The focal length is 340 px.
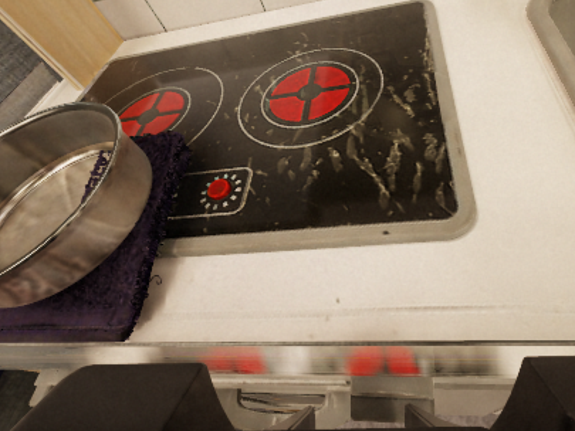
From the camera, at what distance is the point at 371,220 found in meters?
0.138

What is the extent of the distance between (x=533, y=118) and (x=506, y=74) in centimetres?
3.7

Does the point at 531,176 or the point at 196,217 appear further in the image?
the point at 196,217

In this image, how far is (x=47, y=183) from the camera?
211 mm

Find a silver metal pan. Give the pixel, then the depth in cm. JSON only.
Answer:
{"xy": [10, 247], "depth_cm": 19.0}

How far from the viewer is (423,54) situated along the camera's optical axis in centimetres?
18.3

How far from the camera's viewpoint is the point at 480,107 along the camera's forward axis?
152 millimetres

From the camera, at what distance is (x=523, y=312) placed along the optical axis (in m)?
0.101

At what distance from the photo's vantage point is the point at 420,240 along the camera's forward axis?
0.127 meters

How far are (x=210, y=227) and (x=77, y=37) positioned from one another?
0.804 ft

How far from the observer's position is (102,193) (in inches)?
5.86

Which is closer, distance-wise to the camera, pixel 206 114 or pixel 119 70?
pixel 206 114

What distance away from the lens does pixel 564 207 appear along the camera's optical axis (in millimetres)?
111

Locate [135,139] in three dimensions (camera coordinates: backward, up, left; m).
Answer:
(-0.208, 0.044, 0.080)

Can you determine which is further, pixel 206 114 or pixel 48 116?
pixel 206 114

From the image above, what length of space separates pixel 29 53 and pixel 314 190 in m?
0.403

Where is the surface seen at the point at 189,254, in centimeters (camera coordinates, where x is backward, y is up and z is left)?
(-16.9, -1.7, 4.1)

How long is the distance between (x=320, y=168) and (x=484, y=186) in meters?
0.077
